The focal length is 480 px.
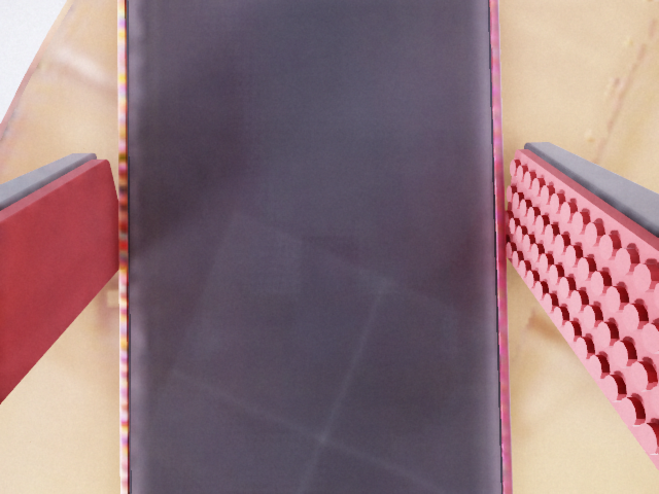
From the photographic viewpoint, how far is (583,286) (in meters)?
0.067

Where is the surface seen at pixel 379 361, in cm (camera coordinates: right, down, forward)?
(1.0, 2.2, 9.4)

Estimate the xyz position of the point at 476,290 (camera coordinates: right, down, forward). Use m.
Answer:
(0.029, 0.009, 0.094)

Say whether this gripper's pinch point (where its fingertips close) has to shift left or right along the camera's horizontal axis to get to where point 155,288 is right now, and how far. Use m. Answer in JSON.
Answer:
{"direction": "left", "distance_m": 0.031}

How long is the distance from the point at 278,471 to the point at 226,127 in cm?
6.9

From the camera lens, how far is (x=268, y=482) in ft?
0.309

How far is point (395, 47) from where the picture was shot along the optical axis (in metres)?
0.096

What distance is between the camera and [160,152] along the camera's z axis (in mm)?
97

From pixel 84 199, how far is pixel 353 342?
0.056 m

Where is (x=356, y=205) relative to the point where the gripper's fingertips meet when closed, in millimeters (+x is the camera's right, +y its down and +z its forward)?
(9, 4, -11)

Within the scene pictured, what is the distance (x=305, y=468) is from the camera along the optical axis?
9.4cm

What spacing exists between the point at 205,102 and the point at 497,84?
0.058 m

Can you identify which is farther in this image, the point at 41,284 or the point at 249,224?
the point at 249,224

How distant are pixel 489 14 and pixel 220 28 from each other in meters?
0.054

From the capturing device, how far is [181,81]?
0.318 ft

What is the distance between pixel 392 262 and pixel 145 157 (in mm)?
54

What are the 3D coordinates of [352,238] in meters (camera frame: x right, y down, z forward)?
(0.005, -0.002, 0.095)

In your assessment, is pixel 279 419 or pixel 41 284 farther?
pixel 279 419

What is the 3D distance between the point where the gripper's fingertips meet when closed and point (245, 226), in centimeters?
1.9

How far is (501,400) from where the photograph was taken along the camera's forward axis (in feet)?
0.305

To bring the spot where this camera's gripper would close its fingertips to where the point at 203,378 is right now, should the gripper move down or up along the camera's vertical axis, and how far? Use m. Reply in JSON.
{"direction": "down", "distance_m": 0.038}

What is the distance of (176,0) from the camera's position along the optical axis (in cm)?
9.7

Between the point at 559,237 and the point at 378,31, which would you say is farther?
the point at 378,31

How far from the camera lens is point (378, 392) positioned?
9.4 cm
